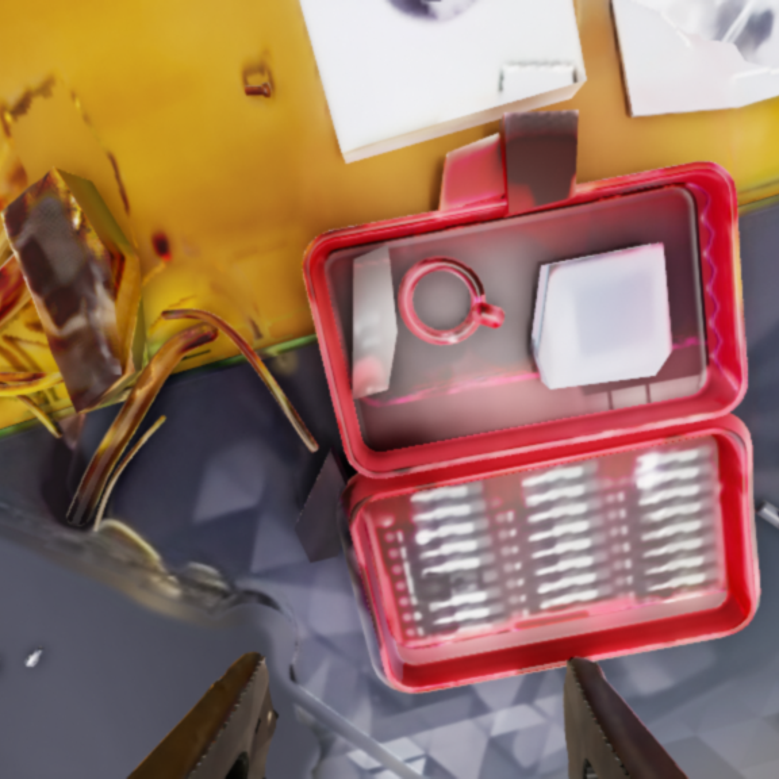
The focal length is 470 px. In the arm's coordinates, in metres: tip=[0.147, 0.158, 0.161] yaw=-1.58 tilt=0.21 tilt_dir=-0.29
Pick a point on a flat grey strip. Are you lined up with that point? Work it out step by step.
Flat grey strip: at (376, 292)
Going straight down, the gripper lands at: (407, 474)
Gap right in the image ≈ -0.012 m
Gap up in the image ≈ 0.073 m
Image right, in the arm's axes = (cos(yaw), sin(yaw)) = (cos(-1.58), sin(-1.58)) = (-0.009, -1.000)
Image up, in the arm's axes = (-sin(yaw), cos(yaw)) = (1.000, -0.009)
Move = gap right · image right + gap up · image up = -0.012 · (-0.009, -1.000) + 0.073 · (1.000, -0.009) = (0.073, 0.011) m
New position = tip + move = (0.147, 0.158) + (0.073, 0.011) = (0.220, 0.169) m
Distance to move = √(0.073² + 0.011²) = 0.074 m
Lined up (within 0.02 m)? 0.074 ≥ 0.02, so no
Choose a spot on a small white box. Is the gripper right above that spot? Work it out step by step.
Small white box: at (621, 341)
Going straight down, the gripper lands at: (407, 474)
Gap right in the image ≈ 0.084 m
Gap up in the image ≈ 0.054 m
Image right, in the arm's axes = (cos(yaw), sin(yaw)) = (cos(-1.58), sin(-1.58)) = (-0.009, -1.000)
Image up, in the arm's axes = (-sin(yaw), cos(yaw)) = (1.000, -0.009)
Move = gap right · image right + gap up · image up = 0.084 · (-0.009, -1.000) + 0.054 · (1.000, -0.009) = (0.053, -0.084) m
New position = tip + move = (0.147, 0.158) + (0.053, -0.084) = (0.200, 0.074) m
Distance to move = √(0.053² + (-0.084)²) = 0.099 m
Lined up (within 0.02 m)? 0.099 ≥ 0.02, so no
